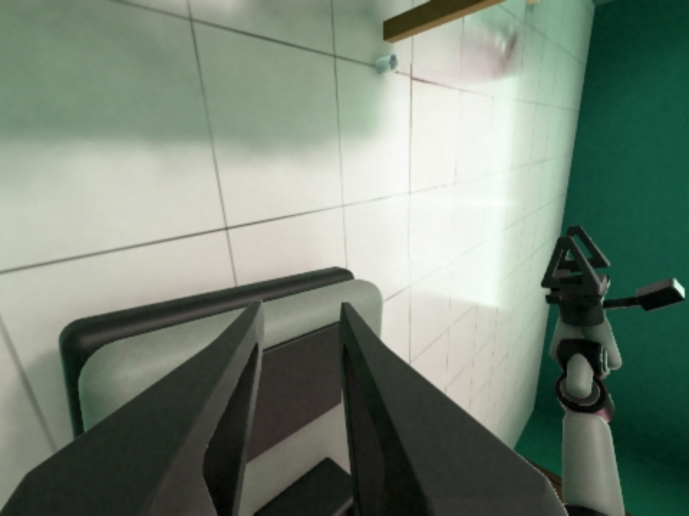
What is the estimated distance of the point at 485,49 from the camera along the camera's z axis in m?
1.197

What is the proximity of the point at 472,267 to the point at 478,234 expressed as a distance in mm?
148

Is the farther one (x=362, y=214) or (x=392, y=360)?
(x=362, y=214)

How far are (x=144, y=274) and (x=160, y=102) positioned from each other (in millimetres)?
253

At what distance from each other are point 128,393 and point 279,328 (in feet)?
0.595

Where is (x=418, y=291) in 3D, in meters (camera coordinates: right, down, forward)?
(0.248, 0.117, 1.119)

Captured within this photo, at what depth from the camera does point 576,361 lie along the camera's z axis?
51.0 cm

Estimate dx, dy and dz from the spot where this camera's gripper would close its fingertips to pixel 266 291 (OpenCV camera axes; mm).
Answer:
(-113, 34, 383)

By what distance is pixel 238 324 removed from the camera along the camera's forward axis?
88 mm

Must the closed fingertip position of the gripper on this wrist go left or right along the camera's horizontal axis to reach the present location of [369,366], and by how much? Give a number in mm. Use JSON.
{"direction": "right", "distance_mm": 22}

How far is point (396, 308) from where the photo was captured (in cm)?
102.9

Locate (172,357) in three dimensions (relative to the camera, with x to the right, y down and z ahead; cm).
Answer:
(-18.3, 10.6, 31.7)

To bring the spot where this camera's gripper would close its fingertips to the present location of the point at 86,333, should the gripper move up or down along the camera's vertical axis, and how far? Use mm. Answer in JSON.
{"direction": "down", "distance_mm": 63}

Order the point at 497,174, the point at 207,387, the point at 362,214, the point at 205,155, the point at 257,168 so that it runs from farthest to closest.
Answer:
1. the point at 497,174
2. the point at 362,214
3. the point at 257,168
4. the point at 205,155
5. the point at 207,387

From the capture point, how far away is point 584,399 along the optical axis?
1.612 feet

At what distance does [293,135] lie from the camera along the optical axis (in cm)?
61.6

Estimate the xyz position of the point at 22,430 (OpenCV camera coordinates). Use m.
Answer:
(-0.417, 0.223, 0.368)

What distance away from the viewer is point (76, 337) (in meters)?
0.316

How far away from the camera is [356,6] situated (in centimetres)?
68.7

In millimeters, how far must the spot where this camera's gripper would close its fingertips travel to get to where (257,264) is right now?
509

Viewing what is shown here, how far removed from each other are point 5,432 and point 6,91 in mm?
409

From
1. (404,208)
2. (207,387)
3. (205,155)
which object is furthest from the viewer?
(404,208)

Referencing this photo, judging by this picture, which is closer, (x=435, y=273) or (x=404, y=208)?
(x=404, y=208)

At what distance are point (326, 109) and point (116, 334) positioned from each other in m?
0.568

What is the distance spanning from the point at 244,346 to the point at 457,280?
1.367 meters

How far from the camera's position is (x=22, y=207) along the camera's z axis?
0.337 meters

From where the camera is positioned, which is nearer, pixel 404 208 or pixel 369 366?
pixel 369 366
